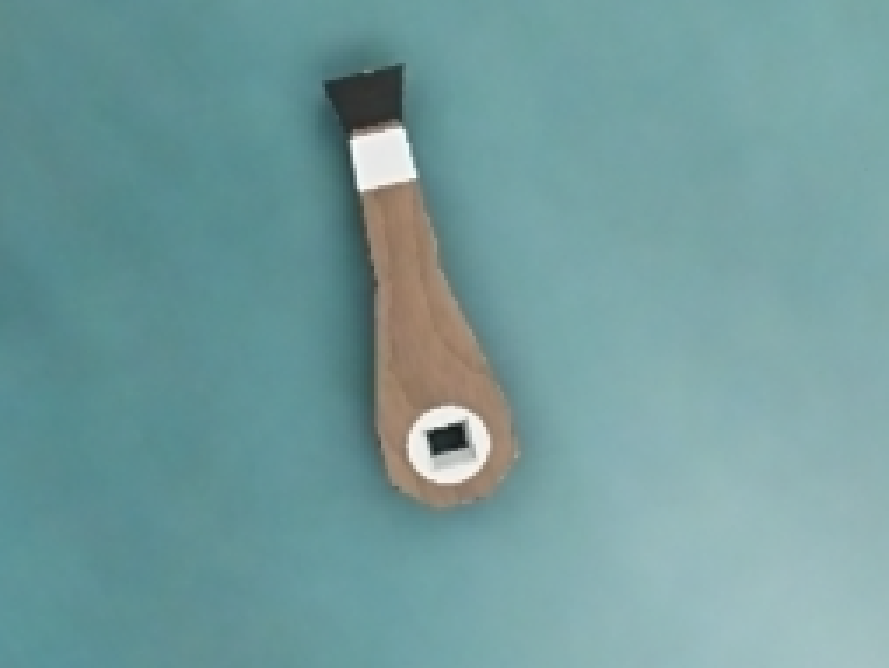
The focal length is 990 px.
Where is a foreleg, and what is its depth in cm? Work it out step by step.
Position in the image: (411, 334)
Endpoints: (366, 74), (461, 503)
Span in pixels = √((461 - 366)² + (503 - 74)²) = 439 px
Physical span ≈ 8.2 cm
Depth = focal length · physical span / span in pixels = 990 · 8.2 / 439 = 18.5 cm
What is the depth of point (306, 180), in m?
0.18
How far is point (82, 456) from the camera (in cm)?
18.1
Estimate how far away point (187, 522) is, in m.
0.19
